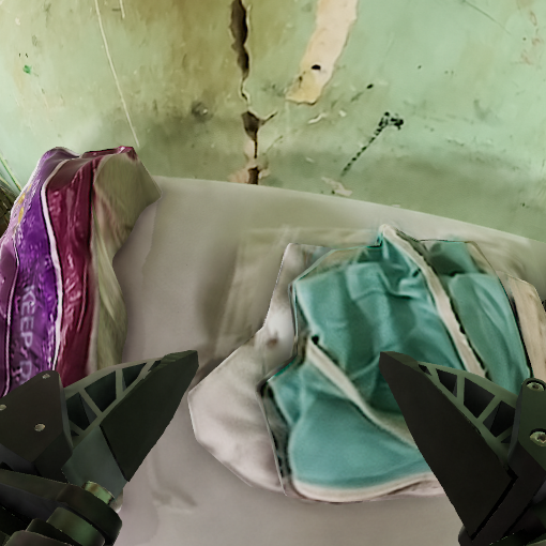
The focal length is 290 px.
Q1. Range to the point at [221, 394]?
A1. The camera is 0.143 m from the point at [221, 394].

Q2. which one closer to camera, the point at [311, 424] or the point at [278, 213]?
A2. the point at [311, 424]

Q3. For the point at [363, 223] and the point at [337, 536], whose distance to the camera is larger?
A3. It's the point at [363, 223].

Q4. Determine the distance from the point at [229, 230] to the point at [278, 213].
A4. Just about 0.046 m.

